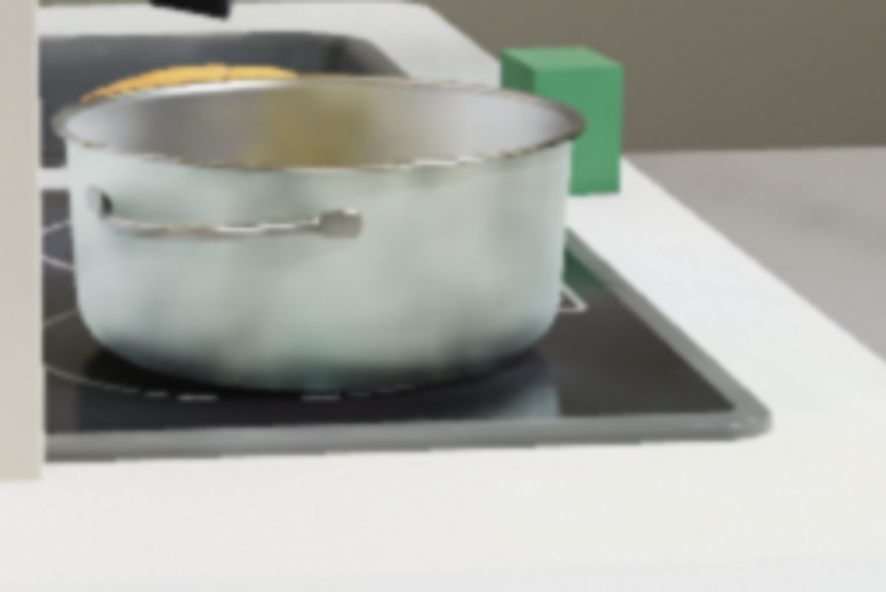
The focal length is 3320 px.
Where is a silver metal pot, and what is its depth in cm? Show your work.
Location: (344, 246)
Opposite edges: (74, 234), (563, 234)
Apparent size = 563 − 74 = 489 px
Real size ≈ 10.8 cm
Depth = focal length × real size ÷ apparent size = 3320 × 10.8 ÷ 489 = 73.3 cm
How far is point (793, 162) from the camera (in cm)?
163.5
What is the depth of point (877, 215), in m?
1.51
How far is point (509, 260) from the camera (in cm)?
72.1
